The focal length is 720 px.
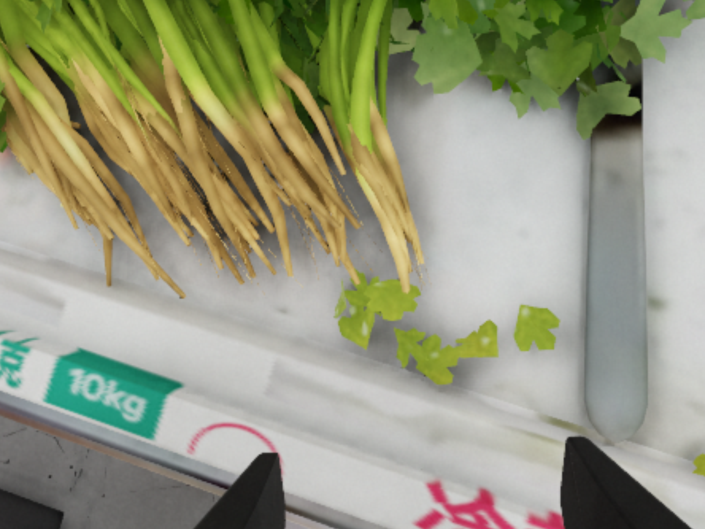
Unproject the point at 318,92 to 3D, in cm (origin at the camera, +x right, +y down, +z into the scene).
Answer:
(-1.1, -5.5, 23.1)

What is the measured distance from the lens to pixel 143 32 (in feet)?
0.70

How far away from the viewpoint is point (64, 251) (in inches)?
10.03

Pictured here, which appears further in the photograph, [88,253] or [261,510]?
[88,253]

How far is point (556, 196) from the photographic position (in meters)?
0.23

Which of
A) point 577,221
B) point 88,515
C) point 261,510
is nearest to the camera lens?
point 261,510

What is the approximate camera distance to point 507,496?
20.5 centimetres

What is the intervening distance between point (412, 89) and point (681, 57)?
0.282 ft

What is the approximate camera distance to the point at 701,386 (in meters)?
0.22

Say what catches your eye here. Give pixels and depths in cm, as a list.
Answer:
- knife (626, 385): 21.1 cm

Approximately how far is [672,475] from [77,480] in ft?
2.88

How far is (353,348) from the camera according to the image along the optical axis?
0.23 m

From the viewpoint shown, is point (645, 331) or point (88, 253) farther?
point (88, 253)

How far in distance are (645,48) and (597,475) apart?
15.4 centimetres

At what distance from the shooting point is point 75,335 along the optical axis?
23.1cm

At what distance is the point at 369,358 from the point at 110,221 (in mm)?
93

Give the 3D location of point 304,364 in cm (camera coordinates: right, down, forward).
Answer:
(-1.4, 3.0, 21.8)

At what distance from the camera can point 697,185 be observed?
21.8 cm
